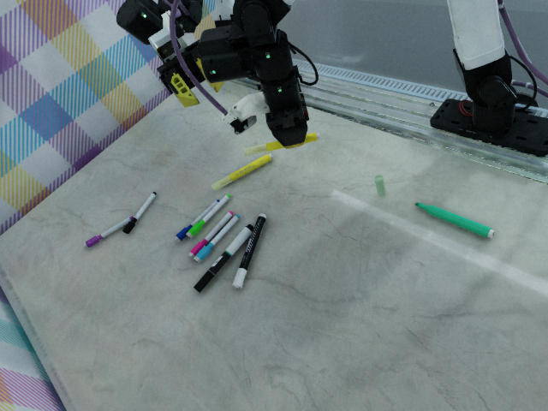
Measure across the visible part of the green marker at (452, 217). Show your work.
Real size ≈ 12.3 cm
Opposite edges: (415, 203), (493, 234)
Size in pixels = √((493 − 415)² + (234 − 203)²) = 84 px
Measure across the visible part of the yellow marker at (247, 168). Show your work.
Real size ≈ 9.8 cm
Opposite edges: (230, 178), (272, 155)
Size in pixels = √((272 − 230)² + (178 − 155)²) = 48 px
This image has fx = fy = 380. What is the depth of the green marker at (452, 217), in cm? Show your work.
Distance = focal length × real size ÷ size in pixels = 380 × 12.3 ÷ 84 = 55.6 cm
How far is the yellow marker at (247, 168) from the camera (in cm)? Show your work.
Distance = focal length × real size ÷ size in pixels = 380 × 9.8 ÷ 48 = 77.6 cm
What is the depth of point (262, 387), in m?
0.521
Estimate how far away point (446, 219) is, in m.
0.583
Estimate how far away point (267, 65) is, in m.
0.545
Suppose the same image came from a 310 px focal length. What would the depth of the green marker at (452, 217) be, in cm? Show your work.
Distance = focal length × real size ÷ size in pixels = 310 × 12.3 ÷ 84 = 45.4 cm
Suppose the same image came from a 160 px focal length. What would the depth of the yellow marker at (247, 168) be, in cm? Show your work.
Distance = focal length × real size ÷ size in pixels = 160 × 9.8 ÷ 48 = 32.7 cm
